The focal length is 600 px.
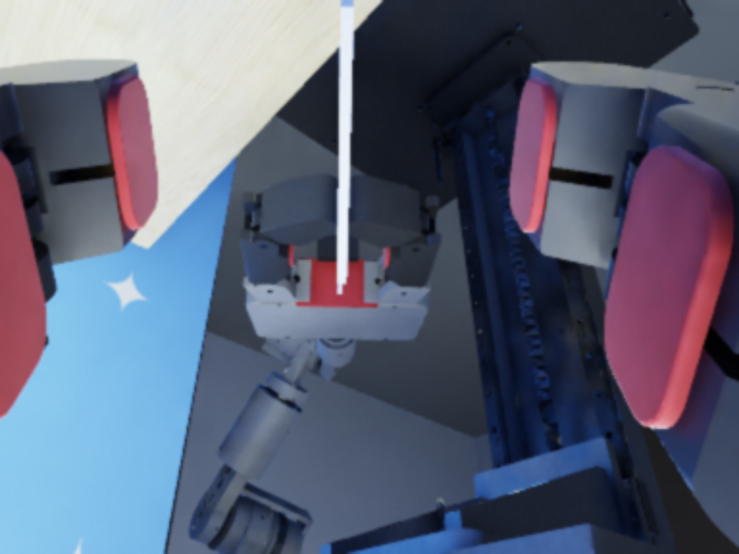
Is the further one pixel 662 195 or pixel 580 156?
pixel 580 156

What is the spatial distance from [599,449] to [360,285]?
0.821 feet

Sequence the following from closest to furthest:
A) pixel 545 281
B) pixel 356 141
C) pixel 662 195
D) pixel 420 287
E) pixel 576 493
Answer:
1. pixel 662 195
2. pixel 576 493
3. pixel 420 287
4. pixel 545 281
5. pixel 356 141

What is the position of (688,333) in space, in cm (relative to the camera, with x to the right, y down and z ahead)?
(3.6, 0.6, 6.9)

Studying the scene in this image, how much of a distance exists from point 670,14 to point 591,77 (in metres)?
0.852

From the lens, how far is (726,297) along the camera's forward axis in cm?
6.6

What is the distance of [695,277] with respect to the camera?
0.067m

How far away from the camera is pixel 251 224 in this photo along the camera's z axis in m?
0.470

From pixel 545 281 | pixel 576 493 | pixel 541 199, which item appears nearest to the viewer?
pixel 541 199

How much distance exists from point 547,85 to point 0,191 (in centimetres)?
10.8

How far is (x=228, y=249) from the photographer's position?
1.885 m

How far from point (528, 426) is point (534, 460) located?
10.1 centimetres

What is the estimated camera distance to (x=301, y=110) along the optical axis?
37.47 inches

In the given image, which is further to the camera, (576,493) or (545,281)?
(545,281)

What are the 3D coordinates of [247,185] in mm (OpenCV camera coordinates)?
(-342, -256, 1660)

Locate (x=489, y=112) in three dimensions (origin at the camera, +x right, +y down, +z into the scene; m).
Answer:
(0.173, -0.237, 0.872)

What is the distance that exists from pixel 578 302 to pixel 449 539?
14.08 inches

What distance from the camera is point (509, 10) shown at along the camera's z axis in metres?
0.824

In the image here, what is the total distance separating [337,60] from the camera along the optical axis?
0.880m

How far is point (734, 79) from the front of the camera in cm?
141.3

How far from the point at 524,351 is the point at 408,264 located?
0.895 feet

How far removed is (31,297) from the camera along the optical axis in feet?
0.289

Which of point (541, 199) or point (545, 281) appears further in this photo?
point (545, 281)
